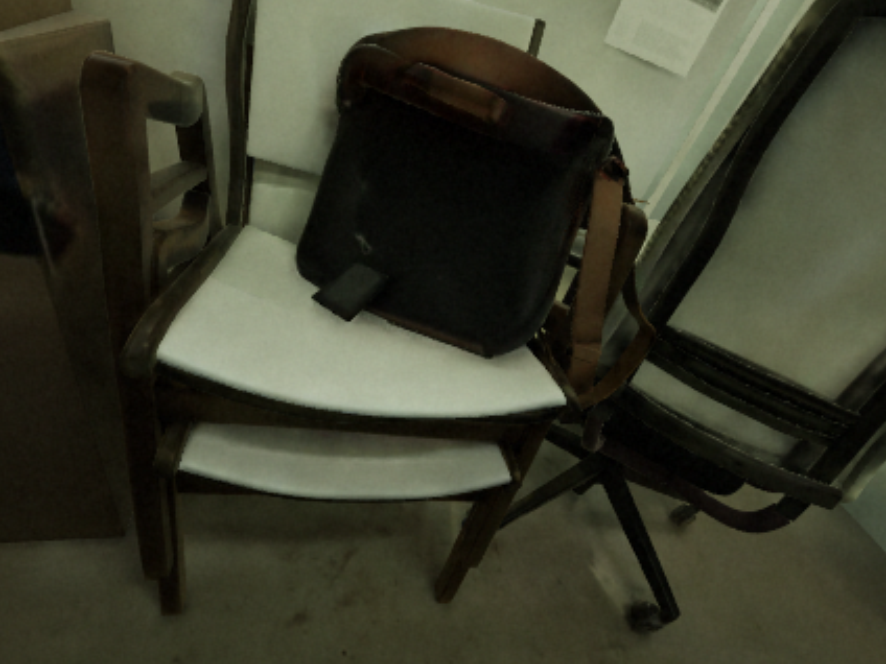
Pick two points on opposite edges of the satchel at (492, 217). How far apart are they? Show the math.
Real size ≈ 34.8 cm
Edge pixels: (445, 344), (549, 65)
Apparent size = √((549 - 445)² + (344 - 65)²) = 298 px
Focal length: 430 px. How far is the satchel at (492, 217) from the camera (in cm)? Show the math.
Depth = focal length × real size / apparent size = 430 × 34.8 / 298 = 50.2 cm
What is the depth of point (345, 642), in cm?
78.0
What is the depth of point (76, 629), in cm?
68.4
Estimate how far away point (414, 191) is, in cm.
58.9
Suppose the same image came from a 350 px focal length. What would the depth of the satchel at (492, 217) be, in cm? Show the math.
Depth = focal length × real size / apparent size = 350 × 34.8 / 298 = 40.9 cm
